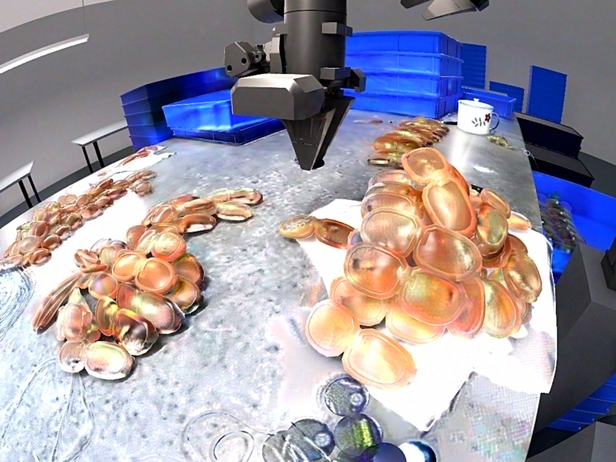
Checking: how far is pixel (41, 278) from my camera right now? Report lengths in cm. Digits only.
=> 31.1
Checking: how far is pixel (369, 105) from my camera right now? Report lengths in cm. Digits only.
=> 105.4
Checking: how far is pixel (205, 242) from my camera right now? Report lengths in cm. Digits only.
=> 36.4
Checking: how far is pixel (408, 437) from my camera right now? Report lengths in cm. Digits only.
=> 14.7
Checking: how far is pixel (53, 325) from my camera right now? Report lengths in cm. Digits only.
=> 23.5
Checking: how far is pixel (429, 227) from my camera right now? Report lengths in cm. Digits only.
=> 20.2
